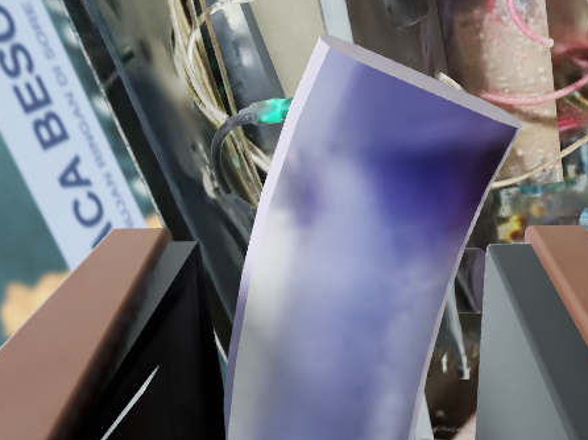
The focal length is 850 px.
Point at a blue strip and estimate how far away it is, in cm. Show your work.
Pixel: (369, 248)
Edge pixels: (237, 298), (433, 351)
Span in the image = sqrt((433 - 237)**2 + (351 - 298)**2) = 203 px
Real span ~ 1.4 cm
Depth = focal length * real span / span in the image = 850 * 1.4 / 203 = 5.9 cm
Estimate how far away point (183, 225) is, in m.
0.437
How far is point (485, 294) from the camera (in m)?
0.060
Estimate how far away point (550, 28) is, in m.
0.412
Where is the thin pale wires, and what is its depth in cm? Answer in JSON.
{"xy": [178, 37], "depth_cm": 38.9}
